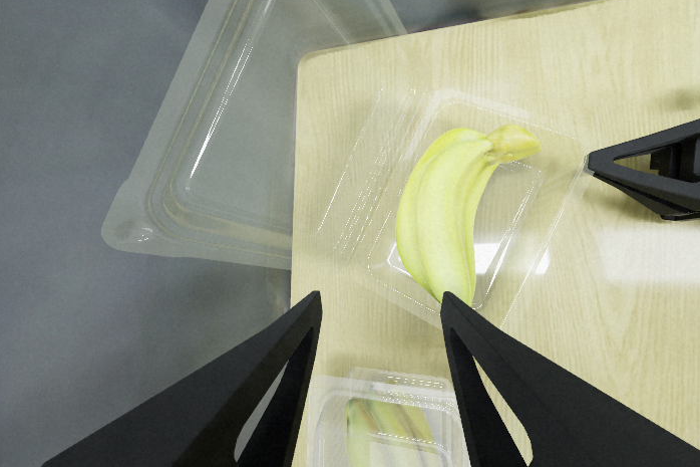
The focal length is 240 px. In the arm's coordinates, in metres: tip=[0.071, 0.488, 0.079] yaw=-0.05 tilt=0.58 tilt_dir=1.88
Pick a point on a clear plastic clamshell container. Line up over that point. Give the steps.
Clear plastic clamshell container: pixel (300, 182)
Going straight down, the gripper lands at: (409, 273)
Gap right in the picture ≈ -0.086 m
Gap up in the picture ≈ 0.077 m
Picture right, in the arm's axes = (cos(yaw), sin(yaw)) = (cos(-0.05), sin(-0.05)) = (0.999, -0.050)
Picture up, in the arm's axes = (-sin(yaw), cos(yaw)) = (0.050, 0.999)
Move = gap right × picture right + gap up × picture up = -0.086 × (0.999, -0.050) + 0.077 × (0.050, 0.999) = (-0.082, 0.081) m
Goal = tip + move = (0.071, 0.488) + (-0.082, 0.081) = (-0.011, 0.569) m
Length of the move = √((-0.082)² + 0.081²) = 0.115 m
Lined up to begin with (within 0.02 m)? 0.115 ≥ 0.02, so no
